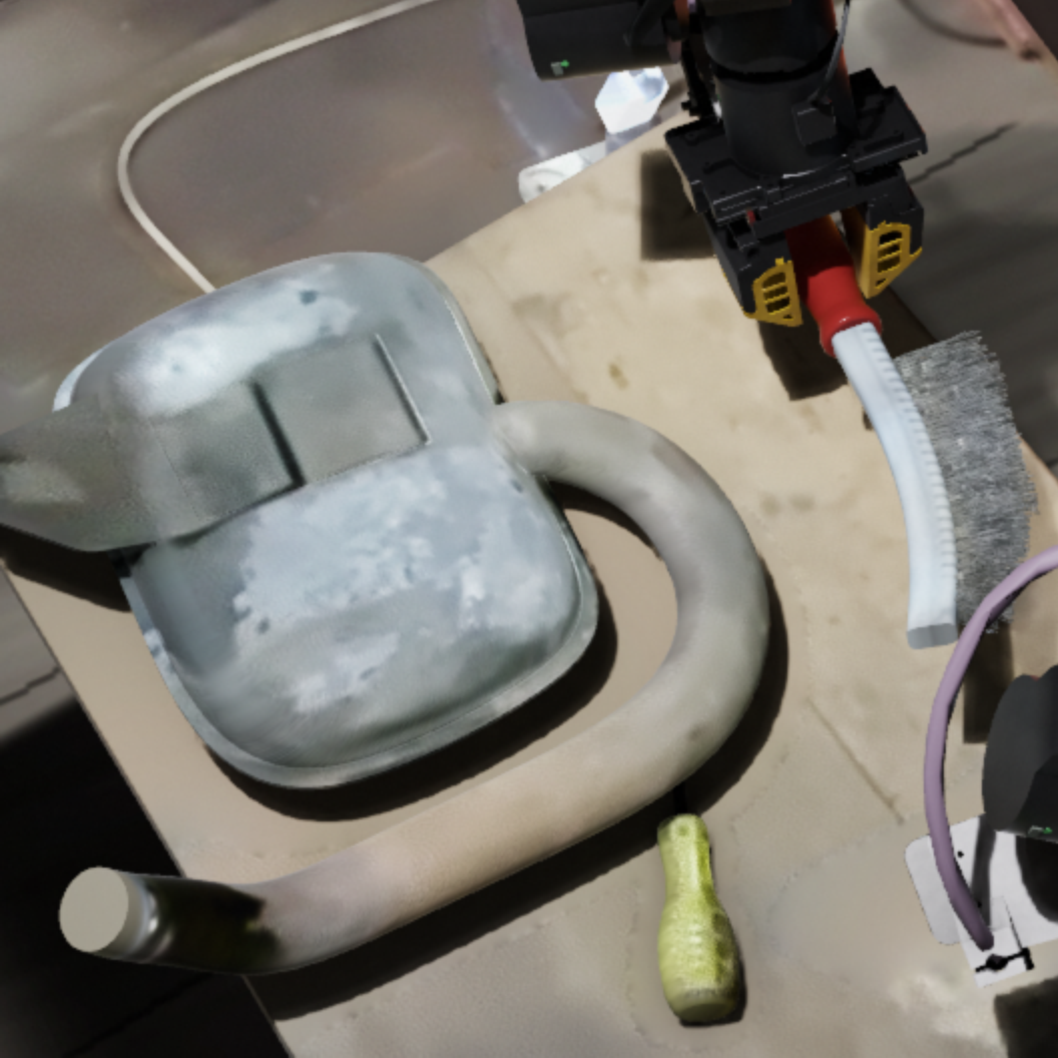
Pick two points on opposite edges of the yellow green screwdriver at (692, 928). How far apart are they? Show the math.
Real size ≈ 9.4 cm
Opposite edges: (674, 815), (708, 1019)
Size in pixels = √((708 - 674)² + (1019 - 815)²) = 207 px
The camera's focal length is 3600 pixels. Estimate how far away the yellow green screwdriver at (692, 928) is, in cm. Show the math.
Depth = focal length · real size / size in pixels = 3600 · 9.4 / 207 = 163.5 cm
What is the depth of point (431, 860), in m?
1.514
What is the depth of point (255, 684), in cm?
154.9
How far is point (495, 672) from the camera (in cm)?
157.0
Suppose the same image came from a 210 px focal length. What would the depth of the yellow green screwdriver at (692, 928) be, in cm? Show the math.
Depth = focal length · real size / size in pixels = 210 · 9.4 / 207 = 9.5 cm
